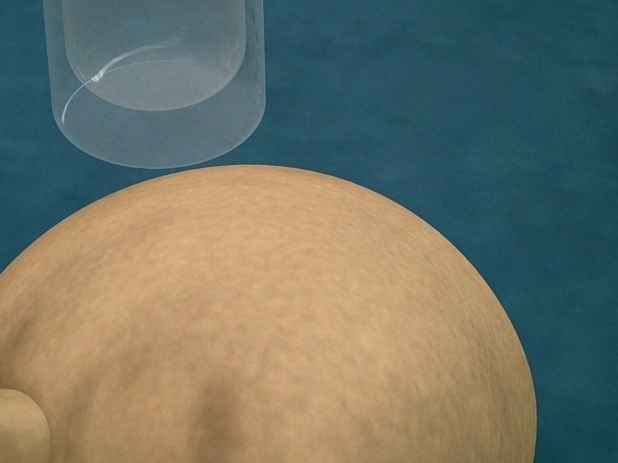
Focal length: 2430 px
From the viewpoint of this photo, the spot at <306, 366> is 46 cm away.
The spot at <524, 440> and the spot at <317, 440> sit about 11 cm from each other.
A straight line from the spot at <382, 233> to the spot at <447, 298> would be 2 cm long.
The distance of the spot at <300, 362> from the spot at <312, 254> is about 3 cm.
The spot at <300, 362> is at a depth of 46 cm.
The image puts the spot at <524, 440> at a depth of 54 cm.
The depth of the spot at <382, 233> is 51 cm.
